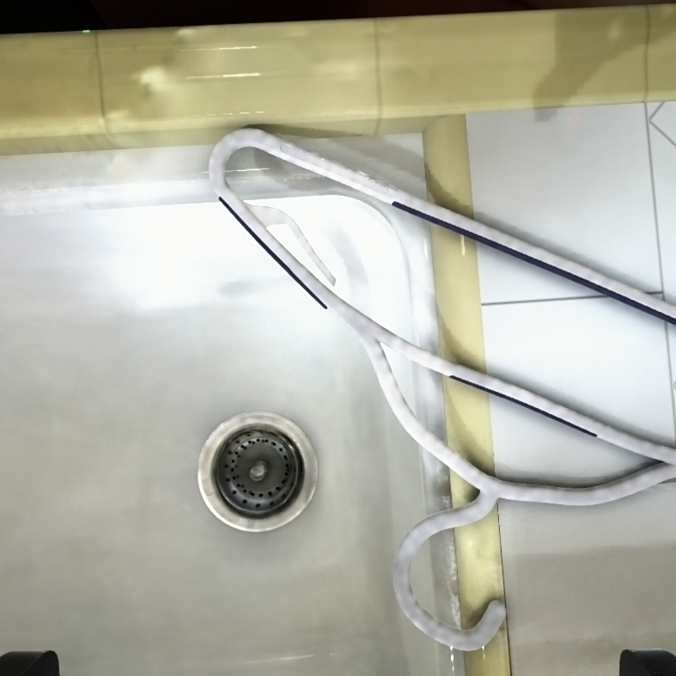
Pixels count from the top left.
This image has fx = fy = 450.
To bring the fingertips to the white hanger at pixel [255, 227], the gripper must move 4 centimetres to the left, 10 centimetres up and 17 centimetres forward.
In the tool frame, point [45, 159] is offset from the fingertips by 17 centimetres to the left, 15 centimetres up and 20 centimetres forward.
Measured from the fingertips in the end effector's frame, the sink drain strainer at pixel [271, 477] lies 6 centimetres to the left, 11 centimetres down and 36 centimetres forward.
